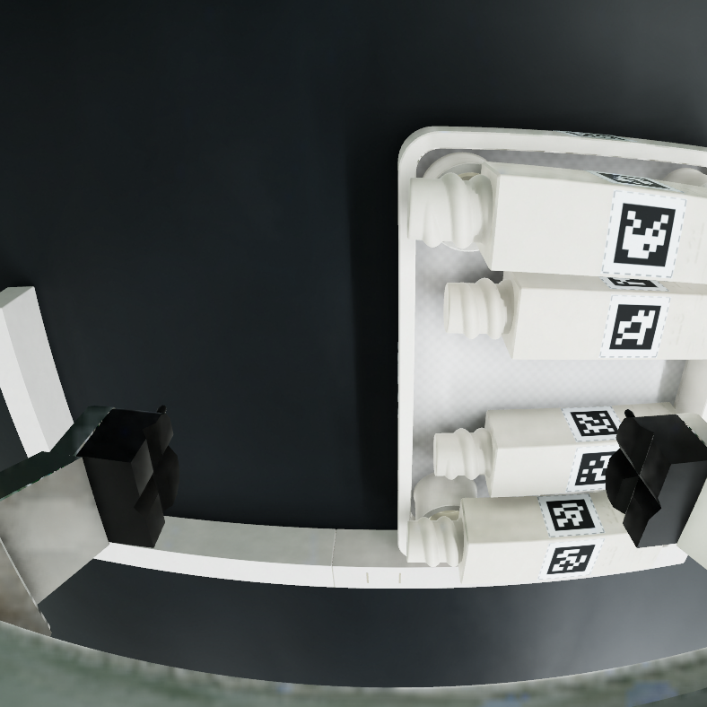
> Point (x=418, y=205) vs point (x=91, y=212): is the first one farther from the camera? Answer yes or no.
No
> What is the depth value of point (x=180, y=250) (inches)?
The picture puts point (x=180, y=250) at a depth of 8.8 in.
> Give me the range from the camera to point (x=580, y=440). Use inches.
The estimated depth of point (x=580, y=440) from the camera is 8.4 in.
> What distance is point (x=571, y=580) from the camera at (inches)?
From where the picture was taken, point (x=571, y=580) is about 12.3 in away.
